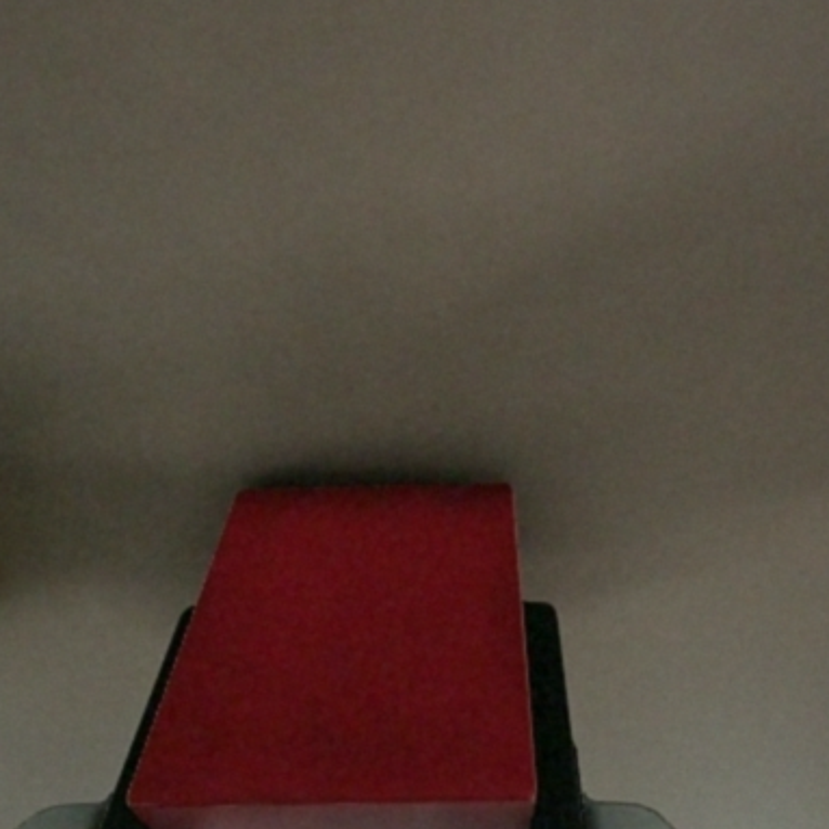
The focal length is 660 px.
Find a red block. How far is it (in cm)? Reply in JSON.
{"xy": [349, 749], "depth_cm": 8.0}
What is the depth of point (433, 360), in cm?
9.9
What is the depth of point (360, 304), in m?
0.092
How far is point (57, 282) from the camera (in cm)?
9.0
